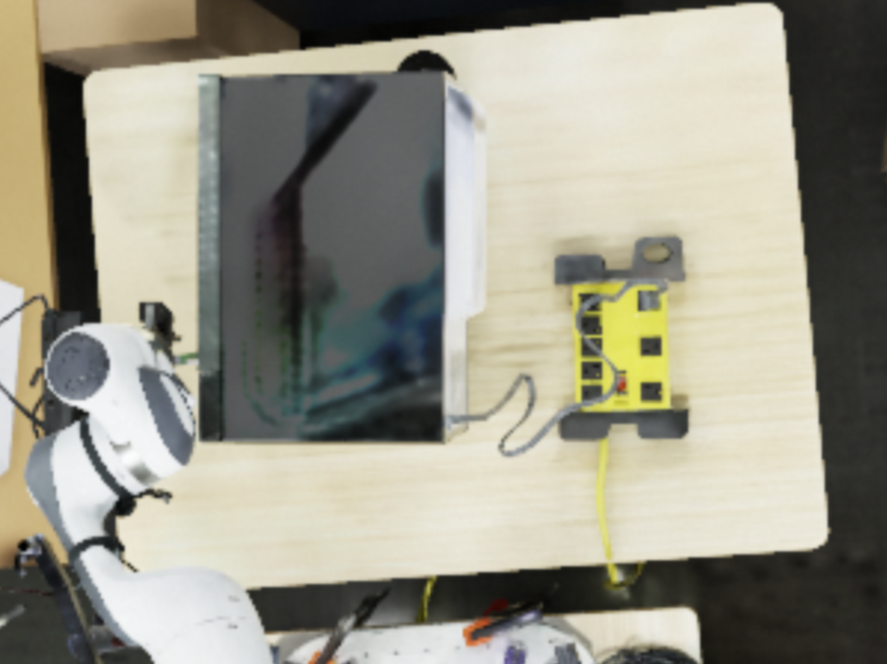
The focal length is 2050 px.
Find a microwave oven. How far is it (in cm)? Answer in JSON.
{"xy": [348, 318], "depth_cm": 238.7}
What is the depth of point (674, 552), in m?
2.587
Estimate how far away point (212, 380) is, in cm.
241.4
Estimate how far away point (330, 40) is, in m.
3.528
